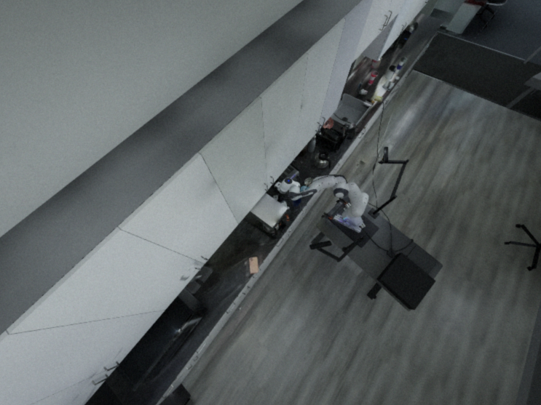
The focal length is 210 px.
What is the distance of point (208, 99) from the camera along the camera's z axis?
0.970 m

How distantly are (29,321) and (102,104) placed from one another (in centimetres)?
74.1

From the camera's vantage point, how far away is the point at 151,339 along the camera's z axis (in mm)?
1510

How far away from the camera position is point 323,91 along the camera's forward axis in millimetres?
1590

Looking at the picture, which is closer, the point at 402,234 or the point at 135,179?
the point at 135,179

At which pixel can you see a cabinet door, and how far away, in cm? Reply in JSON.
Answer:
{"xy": [286, 119], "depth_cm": 132.7}

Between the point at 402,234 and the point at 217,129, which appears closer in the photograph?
the point at 217,129

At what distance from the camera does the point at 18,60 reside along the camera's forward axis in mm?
541

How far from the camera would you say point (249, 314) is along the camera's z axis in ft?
8.613

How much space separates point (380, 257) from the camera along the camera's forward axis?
2.141 meters

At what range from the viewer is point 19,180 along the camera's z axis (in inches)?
26.79

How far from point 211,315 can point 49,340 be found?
1256mm

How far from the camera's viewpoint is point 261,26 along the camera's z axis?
45.07 inches

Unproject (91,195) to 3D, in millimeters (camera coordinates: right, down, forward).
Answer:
(-676, -25, 782)

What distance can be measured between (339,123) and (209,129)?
2.271 metres

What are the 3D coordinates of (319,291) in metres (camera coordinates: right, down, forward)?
(0.636, 1.152, 2.714)

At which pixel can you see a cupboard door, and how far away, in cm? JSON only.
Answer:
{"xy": [230, 161], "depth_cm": 106.0}

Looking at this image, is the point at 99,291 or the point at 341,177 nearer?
the point at 99,291

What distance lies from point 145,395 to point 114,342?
91.1 centimetres
